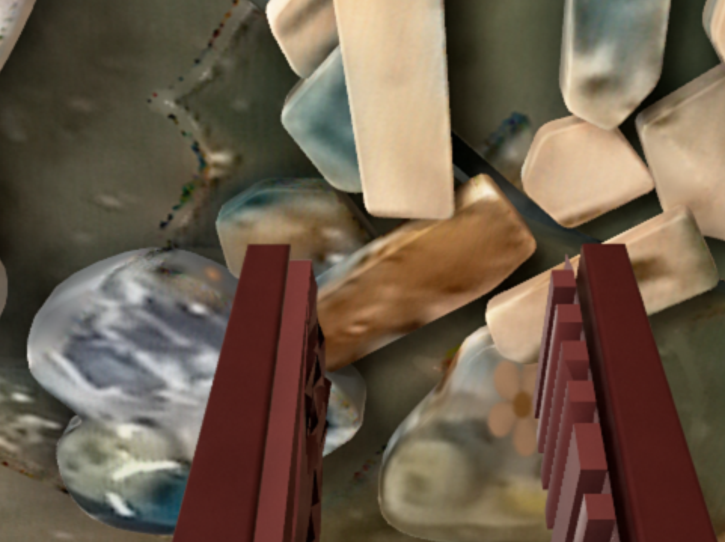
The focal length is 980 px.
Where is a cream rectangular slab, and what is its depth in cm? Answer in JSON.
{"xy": [385, 3], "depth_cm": 11.6}
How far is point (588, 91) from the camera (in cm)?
12.6
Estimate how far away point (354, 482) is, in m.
0.167
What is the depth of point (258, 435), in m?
0.073
